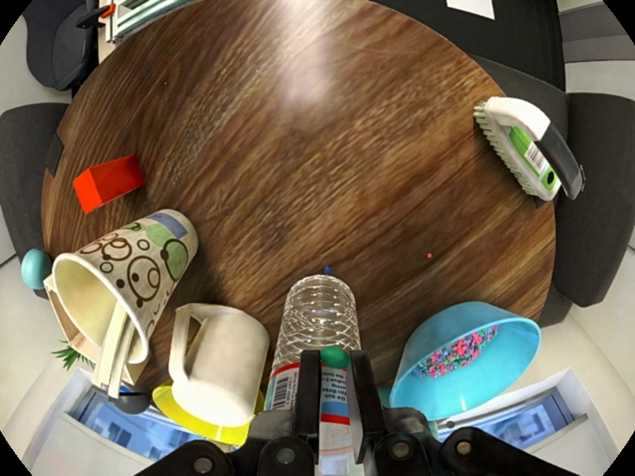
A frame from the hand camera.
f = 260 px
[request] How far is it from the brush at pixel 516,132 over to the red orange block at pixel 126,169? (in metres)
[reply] 0.310 m.
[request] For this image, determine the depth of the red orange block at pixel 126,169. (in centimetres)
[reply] 16.8 cm.
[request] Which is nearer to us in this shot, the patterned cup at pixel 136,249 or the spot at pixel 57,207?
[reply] The patterned cup at pixel 136,249.
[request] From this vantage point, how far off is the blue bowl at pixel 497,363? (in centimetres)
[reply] 23.7 cm.
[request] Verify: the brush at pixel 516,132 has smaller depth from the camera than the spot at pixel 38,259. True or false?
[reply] True.
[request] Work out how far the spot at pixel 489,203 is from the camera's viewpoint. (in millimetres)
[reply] 191 mm.
